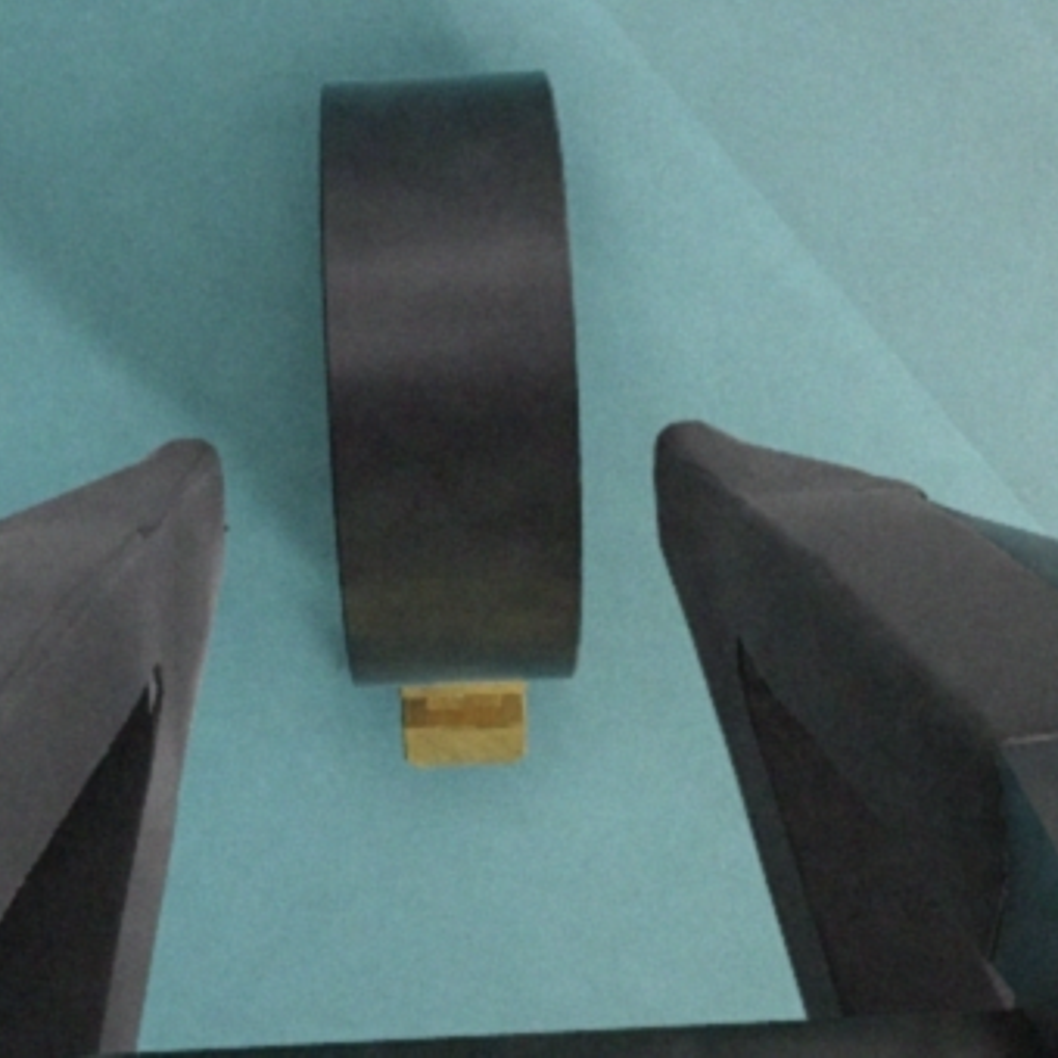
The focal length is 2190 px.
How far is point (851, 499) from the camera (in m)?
0.133
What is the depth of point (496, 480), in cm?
15.8
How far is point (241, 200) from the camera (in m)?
0.201
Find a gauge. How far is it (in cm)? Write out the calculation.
Pixel: (409, 430)
Edges: (329, 426), (578, 414)
Size in pixels = √((578 - 329)² + (426 - 414)²) = 249 px
Actual size ≈ 1.8 cm
Distance = focal length × actual size / size in pixels = 2190 × 1.8 / 249 = 15.8 cm
